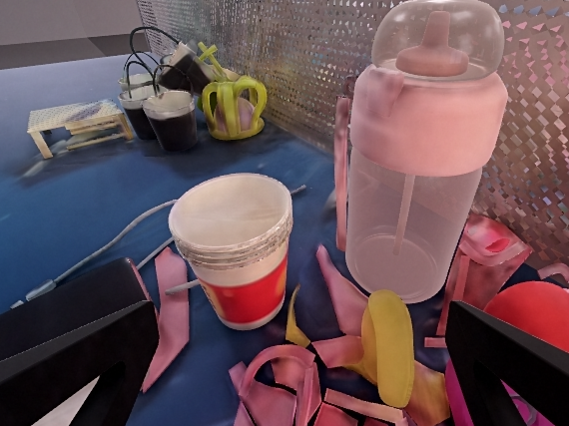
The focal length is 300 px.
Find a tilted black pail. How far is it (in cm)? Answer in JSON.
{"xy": [197, 69], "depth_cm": 44.5}
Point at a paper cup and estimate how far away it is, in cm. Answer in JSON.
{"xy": [255, 212], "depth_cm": 22.8}
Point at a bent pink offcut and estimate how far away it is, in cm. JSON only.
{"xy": [172, 271], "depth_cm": 25.3}
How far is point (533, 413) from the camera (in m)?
0.13
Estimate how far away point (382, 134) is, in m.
0.16
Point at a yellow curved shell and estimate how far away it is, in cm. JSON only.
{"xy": [396, 360], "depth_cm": 15.8}
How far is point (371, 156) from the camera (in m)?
0.17
